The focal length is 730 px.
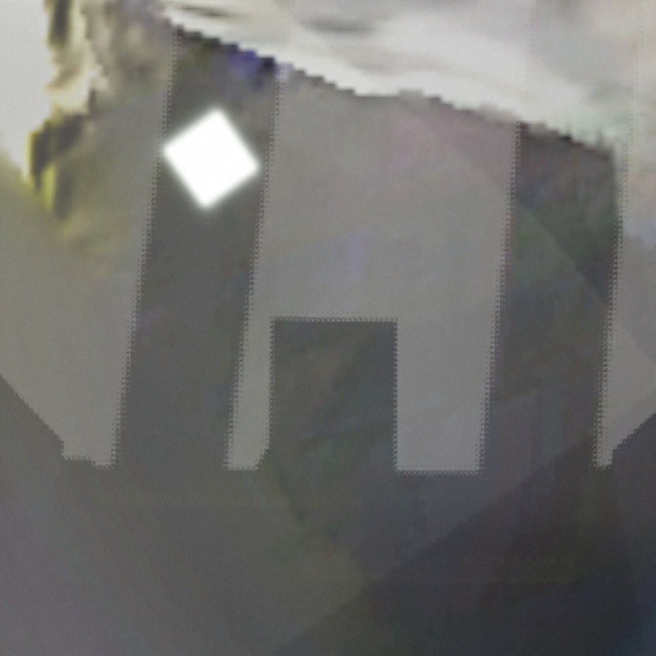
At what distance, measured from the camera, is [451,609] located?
0.066 metres

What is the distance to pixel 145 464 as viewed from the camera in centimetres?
6.7

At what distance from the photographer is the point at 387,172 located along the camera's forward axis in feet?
0.226

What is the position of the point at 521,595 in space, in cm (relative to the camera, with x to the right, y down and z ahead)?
(1.8, 2.4, 6.6)

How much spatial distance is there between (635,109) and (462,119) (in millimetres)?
17

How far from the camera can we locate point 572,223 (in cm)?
6.9

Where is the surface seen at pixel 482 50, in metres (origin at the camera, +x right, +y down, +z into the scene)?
(0.015, -0.027, 0.070)

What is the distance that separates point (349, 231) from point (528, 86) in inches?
0.88

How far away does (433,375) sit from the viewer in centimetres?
6.7

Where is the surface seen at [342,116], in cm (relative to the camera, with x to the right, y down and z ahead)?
(0.1, -2.0, 6.9)

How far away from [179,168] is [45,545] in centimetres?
3.7

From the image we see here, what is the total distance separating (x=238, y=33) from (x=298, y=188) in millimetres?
16

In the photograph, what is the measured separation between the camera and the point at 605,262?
0.068 metres

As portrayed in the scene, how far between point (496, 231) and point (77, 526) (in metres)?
0.047

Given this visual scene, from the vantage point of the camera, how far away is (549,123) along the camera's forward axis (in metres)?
0.069

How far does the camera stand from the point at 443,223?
0.069 metres

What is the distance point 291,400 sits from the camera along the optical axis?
0.067 meters
